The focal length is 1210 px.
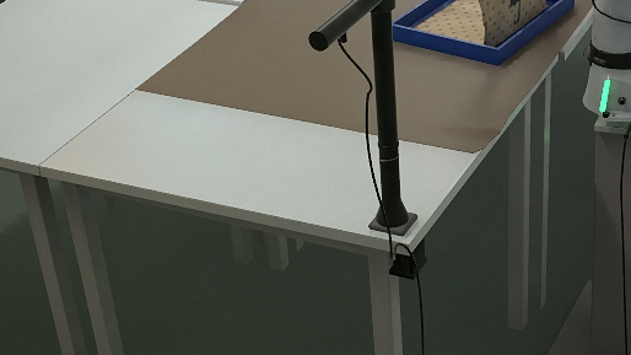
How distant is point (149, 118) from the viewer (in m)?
2.538

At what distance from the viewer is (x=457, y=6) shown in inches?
113.28

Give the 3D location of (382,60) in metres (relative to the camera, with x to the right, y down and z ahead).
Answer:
(0.107, -0.187, 1.943)

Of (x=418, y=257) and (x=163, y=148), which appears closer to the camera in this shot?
(x=418, y=257)

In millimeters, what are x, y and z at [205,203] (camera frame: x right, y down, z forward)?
(-203, 48, 2245)

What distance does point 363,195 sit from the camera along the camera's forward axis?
2214mm

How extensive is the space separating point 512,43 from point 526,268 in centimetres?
60.0

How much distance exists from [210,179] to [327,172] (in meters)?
0.222

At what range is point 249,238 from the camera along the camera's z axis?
10.975ft

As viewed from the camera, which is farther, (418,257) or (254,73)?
(254,73)

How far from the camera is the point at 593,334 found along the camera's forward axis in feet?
9.466

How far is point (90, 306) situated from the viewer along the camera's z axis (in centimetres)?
260.3

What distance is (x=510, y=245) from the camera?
9.514 ft

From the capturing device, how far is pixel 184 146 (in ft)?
7.951

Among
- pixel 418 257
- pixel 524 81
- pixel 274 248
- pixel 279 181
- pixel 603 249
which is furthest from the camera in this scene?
pixel 274 248

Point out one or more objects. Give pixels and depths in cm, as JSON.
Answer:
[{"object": "box", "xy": [414, 17], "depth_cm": 281.9}]

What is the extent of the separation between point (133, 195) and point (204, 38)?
646mm

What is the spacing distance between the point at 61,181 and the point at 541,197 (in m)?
1.151
